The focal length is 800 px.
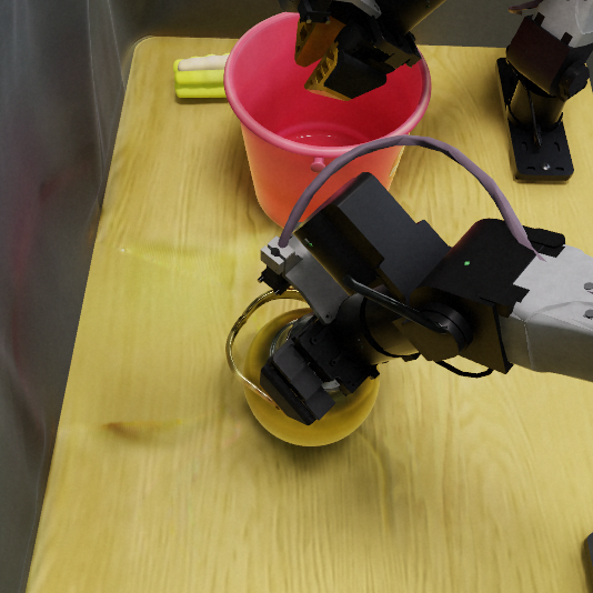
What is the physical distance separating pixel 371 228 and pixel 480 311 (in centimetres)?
9.7

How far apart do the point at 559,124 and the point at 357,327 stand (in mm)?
553

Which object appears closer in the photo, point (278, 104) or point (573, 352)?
point (573, 352)

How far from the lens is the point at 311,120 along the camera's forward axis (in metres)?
0.970

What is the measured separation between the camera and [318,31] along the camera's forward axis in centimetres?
69.8

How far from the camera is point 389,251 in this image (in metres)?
0.504

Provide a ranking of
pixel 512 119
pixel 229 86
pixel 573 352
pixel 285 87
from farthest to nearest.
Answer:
pixel 512 119 → pixel 285 87 → pixel 229 86 → pixel 573 352

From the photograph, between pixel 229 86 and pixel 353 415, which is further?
pixel 229 86

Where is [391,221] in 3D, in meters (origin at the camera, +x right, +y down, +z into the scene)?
(0.061, -0.048, 0.509)

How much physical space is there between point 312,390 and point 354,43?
28.2 cm

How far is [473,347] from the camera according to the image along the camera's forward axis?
0.472 metres

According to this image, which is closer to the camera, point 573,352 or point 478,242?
point 573,352

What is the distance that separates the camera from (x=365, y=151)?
0.566 m

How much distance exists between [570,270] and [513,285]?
0.032 metres

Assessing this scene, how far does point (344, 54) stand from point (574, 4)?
1.068ft

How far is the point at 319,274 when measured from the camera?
2.022ft

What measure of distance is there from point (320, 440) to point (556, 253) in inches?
14.06

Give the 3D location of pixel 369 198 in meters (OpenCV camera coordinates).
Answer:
(0.046, -0.062, 0.507)

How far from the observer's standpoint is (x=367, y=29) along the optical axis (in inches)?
25.40

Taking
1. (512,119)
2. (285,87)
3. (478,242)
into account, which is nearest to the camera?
(478,242)

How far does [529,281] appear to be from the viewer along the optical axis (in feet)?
1.436

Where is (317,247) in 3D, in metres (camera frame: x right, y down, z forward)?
(0.014, -0.033, 0.529)

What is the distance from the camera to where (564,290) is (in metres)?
0.425
